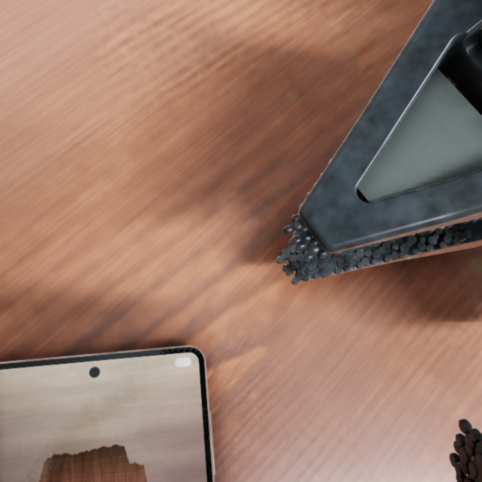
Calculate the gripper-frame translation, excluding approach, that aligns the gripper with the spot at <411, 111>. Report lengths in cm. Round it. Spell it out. Five centimetres right; six centimetres up.
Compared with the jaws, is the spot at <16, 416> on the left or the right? Left.
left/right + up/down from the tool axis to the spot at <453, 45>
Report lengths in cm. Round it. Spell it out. Six centimetres right; eight centimetres up.
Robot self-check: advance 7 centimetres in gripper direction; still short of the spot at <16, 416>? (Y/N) N.
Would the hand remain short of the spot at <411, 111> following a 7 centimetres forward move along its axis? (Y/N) N.
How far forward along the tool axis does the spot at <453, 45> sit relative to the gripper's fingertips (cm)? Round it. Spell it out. Six centimetres.
